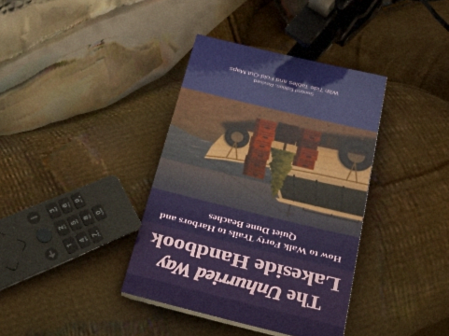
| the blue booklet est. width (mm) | 152 |
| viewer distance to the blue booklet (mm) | 698 |
